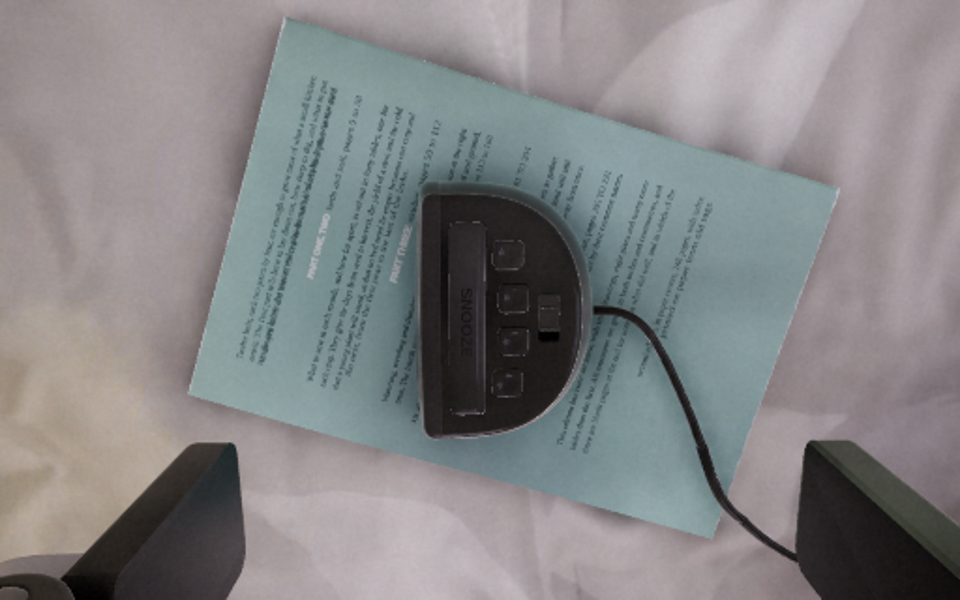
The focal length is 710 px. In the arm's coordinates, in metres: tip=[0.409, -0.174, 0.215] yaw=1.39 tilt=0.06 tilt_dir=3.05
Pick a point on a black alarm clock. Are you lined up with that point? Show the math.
Black alarm clock: at (490, 374)
Where the gripper would land: (499, 323)
Gap right in the image ≈ -0.003 m
Gap up in the image ≈ -0.019 m
Image right, in the arm's axes = (cos(yaw), sin(yaw)) = (cos(1.39), sin(1.39)) = (0.180, 0.984)
Image up, in the arm's axes = (-sin(yaw), cos(yaw)) = (-0.984, 0.180)
Move = gap right · image right + gap up · image up = -0.003 · (0.180, 0.984) + (-0.019) · (-0.984, 0.180) = (0.018, -0.006) m
Goal = tip + move = (0.409, -0.174) + (0.018, -0.006) = (0.427, -0.180) m
Length of the move = √(0.018² + (-0.006)²) = 0.019 m
Lined up (within 0.02 m)? 0.019 < 0.02, so yes
